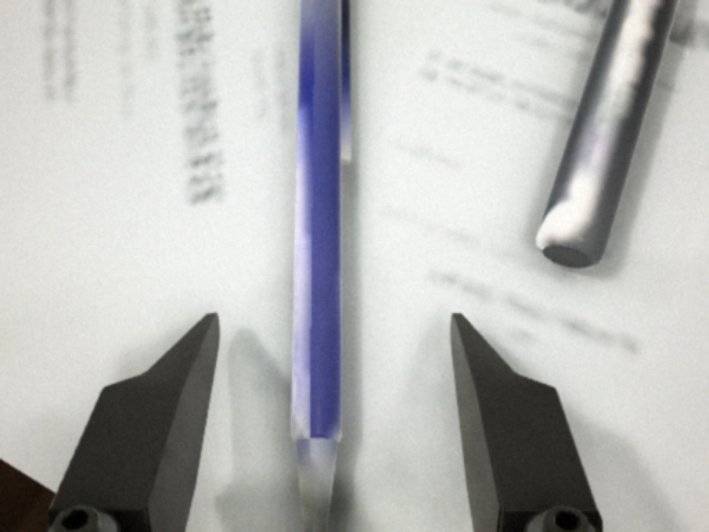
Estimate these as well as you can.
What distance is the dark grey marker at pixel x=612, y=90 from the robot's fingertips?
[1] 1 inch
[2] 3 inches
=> [2]
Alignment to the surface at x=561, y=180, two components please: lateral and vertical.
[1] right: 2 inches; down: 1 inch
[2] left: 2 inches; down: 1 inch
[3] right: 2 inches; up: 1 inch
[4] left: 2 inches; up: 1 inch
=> [3]
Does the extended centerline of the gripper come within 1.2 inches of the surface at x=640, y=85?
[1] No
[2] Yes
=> [1]
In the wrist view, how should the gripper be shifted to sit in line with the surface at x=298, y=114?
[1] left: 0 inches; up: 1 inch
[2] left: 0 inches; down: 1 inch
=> [1]
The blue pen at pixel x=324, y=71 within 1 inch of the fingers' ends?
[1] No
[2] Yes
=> [1]
